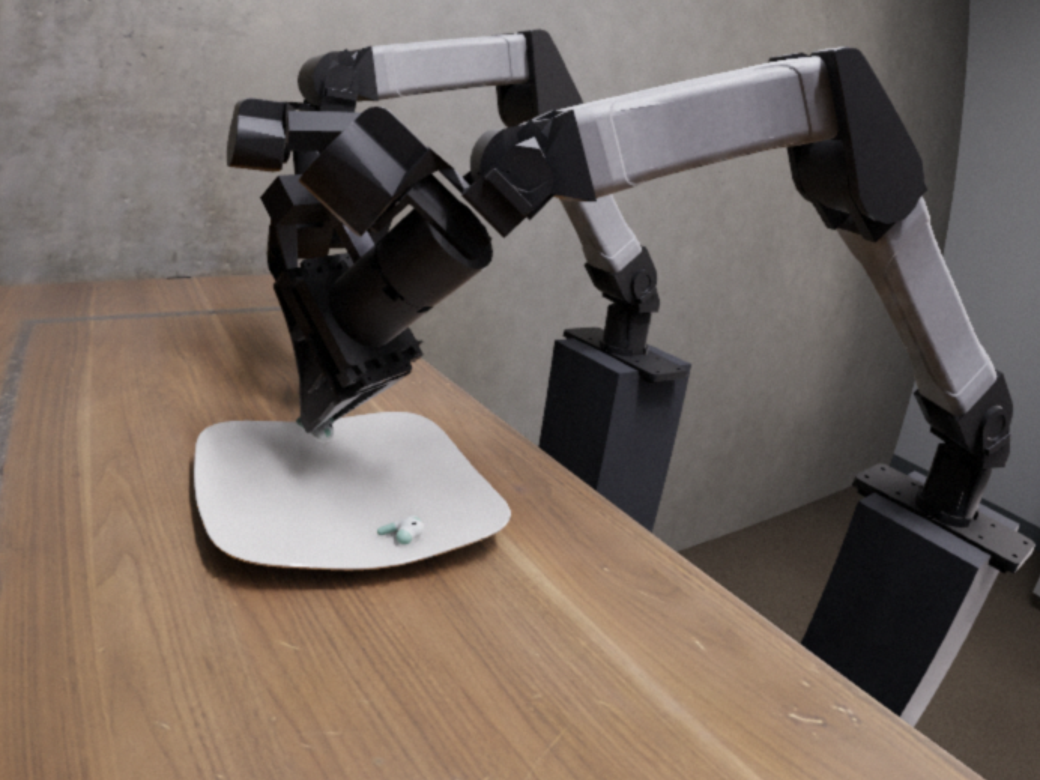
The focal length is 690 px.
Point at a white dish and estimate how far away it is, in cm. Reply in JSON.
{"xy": [310, 493], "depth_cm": 50.0}
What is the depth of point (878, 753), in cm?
27.0
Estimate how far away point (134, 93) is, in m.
1.014
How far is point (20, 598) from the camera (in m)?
0.344
